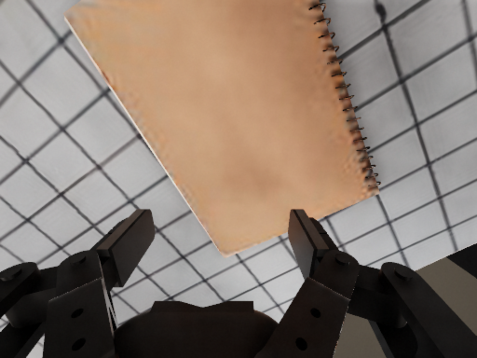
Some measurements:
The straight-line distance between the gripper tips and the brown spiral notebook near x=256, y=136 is 7 cm.
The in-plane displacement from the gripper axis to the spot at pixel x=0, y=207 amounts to 21 cm to the left and 2 cm down.
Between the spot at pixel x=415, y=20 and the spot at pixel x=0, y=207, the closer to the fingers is the spot at pixel x=415, y=20.
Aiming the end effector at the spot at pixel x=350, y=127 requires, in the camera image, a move up.
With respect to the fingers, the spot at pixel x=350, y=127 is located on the right.
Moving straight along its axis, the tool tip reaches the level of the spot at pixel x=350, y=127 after 4 cm.
